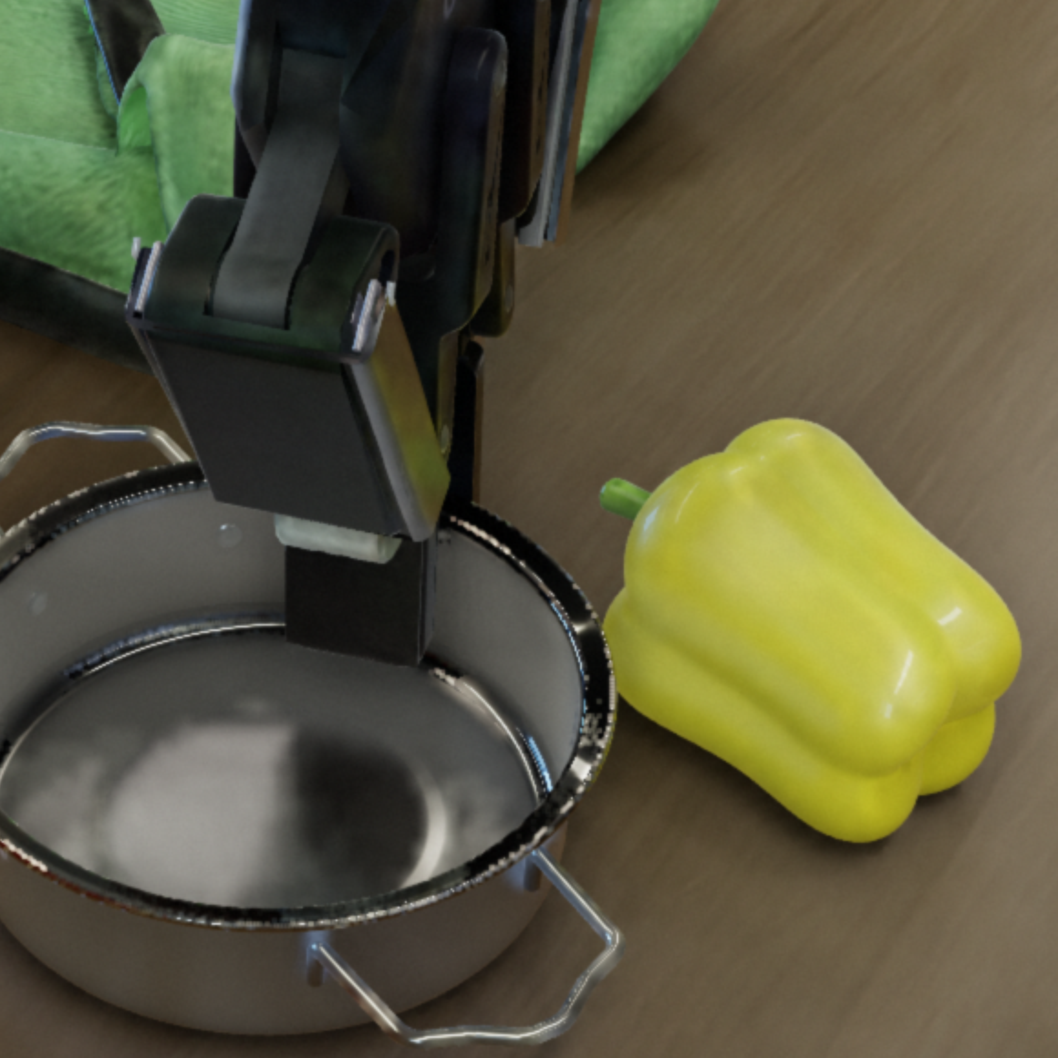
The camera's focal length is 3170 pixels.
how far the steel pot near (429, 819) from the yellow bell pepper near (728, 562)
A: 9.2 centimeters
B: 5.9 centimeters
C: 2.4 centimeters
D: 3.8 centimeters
B
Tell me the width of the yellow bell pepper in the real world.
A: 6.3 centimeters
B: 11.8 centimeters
A
